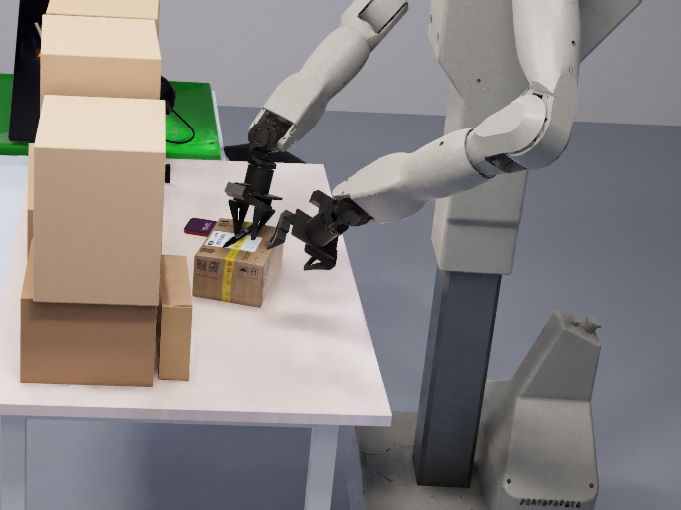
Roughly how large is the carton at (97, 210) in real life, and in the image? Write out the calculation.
Physical span ≈ 39.6 cm
Edge pixels: (94, 303), (101, 96)
Apparent span = √((101 - 94)² + (303 - 96)²) = 207 px
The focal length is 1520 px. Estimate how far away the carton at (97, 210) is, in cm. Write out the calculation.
Depth = focal length · physical span / apparent span = 1520 · 39.6 / 207 = 290.8 cm
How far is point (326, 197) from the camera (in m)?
2.989
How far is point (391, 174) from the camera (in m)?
2.734
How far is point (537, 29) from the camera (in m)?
2.570
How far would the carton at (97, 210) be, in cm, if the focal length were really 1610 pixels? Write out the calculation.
Depth = focal length · physical span / apparent span = 1610 · 39.6 / 207 = 308.0 cm
